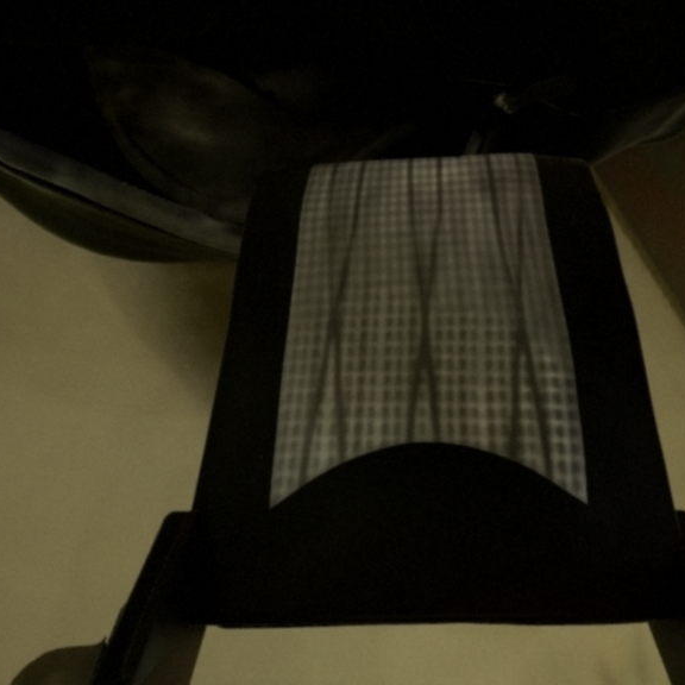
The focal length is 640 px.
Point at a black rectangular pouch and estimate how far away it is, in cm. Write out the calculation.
Position in the image: (473, 324)
Edge pixels: (215, 393), (649, 388)
Size in pixels = sqrt((649 - 215)**2 + (393 - 388)**2) = 434 px
Physical size ~ 8.5 cm
Depth = focal length * physical size / size in pixels = 640 * 8.5 / 434 = 12.5 cm
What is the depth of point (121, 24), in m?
0.19
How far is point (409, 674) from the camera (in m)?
0.34
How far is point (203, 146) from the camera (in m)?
0.31
